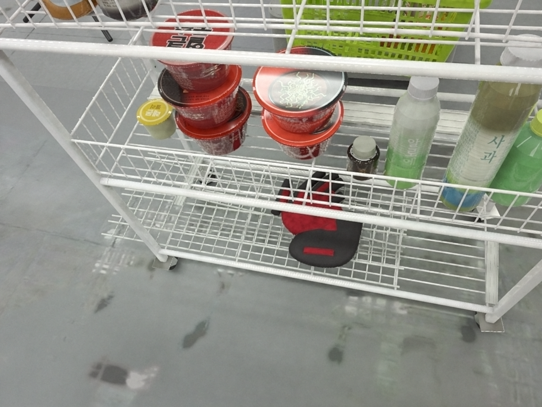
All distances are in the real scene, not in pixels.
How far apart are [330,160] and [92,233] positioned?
25.88 inches

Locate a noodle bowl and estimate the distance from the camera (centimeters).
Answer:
(216,139), 60.8 centimeters

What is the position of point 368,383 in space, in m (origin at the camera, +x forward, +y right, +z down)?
(0.805, 0.190, 0.352)

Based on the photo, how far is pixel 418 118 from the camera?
1.551 feet

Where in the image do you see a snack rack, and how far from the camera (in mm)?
(168,261), 938 mm

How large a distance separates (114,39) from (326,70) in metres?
1.415

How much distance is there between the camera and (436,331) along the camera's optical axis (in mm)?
841

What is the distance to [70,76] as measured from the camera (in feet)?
4.752

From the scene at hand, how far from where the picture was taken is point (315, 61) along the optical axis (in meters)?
0.363

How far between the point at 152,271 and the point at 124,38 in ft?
3.201

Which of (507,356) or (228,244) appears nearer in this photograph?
(507,356)

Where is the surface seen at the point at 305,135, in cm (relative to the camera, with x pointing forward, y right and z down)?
(58.5, 4.9, -9.6)

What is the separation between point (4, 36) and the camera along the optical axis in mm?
1641

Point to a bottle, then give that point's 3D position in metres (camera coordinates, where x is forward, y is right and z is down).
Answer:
(411, 127), at (0.484, 0.165, -0.089)

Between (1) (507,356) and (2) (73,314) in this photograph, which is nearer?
(1) (507,356)

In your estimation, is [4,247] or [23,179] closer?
[4,247]

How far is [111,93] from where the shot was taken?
1369mm

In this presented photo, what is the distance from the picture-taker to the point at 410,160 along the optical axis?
53.3cm

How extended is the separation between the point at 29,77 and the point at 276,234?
1.124m

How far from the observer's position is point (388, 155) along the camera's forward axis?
1.822 ft
